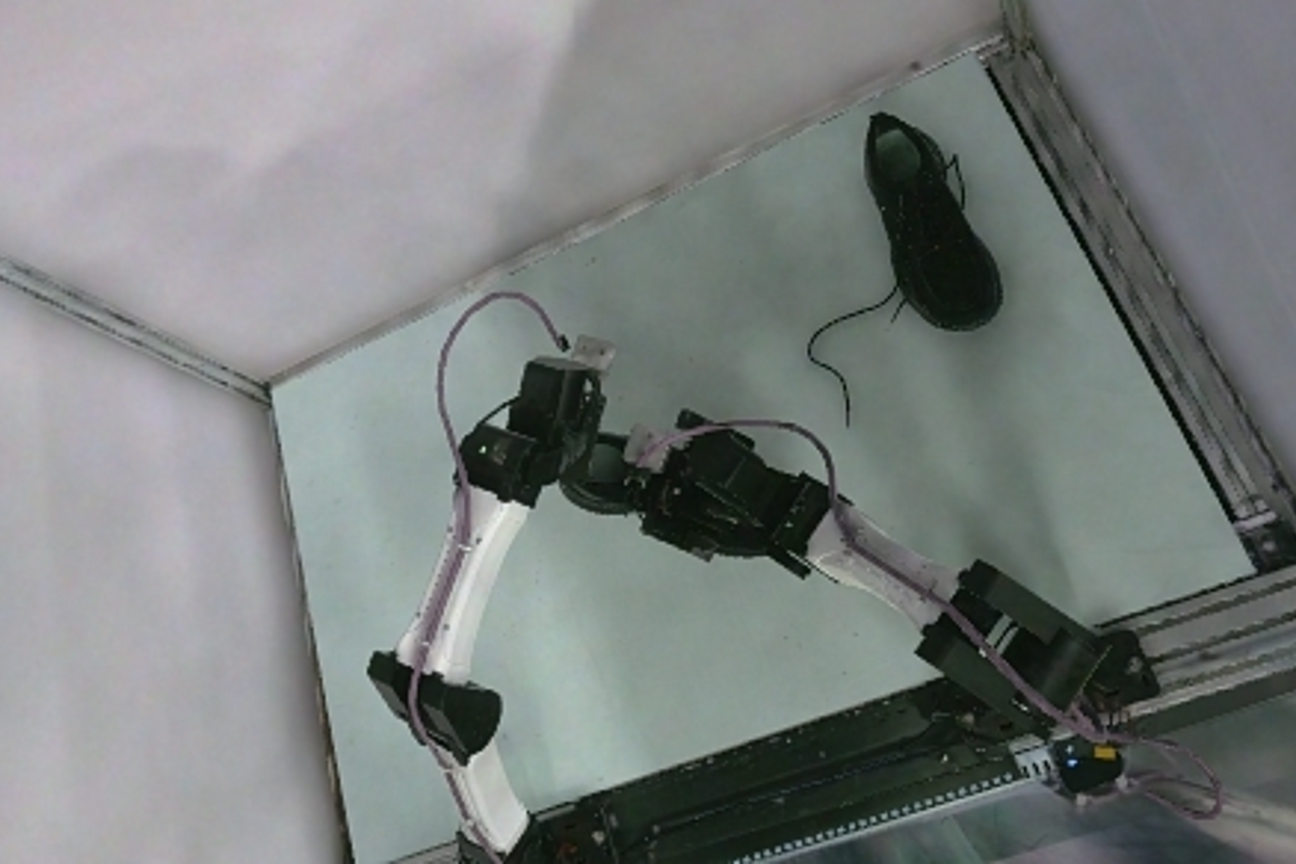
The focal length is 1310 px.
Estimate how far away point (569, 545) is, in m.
1.69
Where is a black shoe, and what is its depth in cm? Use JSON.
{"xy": [930, 250], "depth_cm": 151.2}
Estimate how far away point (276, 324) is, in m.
1.90
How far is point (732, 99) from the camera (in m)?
1.69
